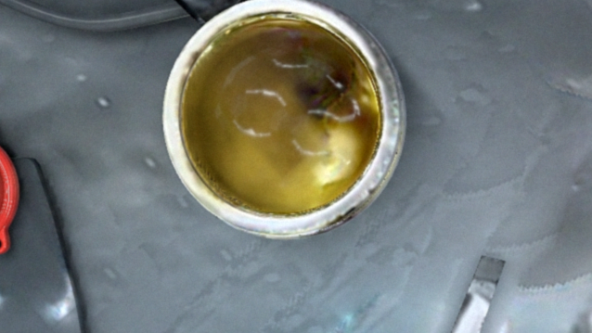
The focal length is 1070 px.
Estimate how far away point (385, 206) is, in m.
0.53
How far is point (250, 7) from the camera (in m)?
0.46
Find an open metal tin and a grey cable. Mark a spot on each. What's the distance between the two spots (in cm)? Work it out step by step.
Open metal tin: at (247, 121), depth ≈ 50.4 cm
Grey cable: at (80, 22), depth ≈ 52.3 cm
Difference in the image plane ≈ 9.7 cm
Depth difference = 52.3 - 50.4 = 1.9 cm
Distance = √(difference in the image plane² + depth difference²) = √(9.7² + 1.9²) = 9.9 cm
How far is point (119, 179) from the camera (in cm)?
53.9
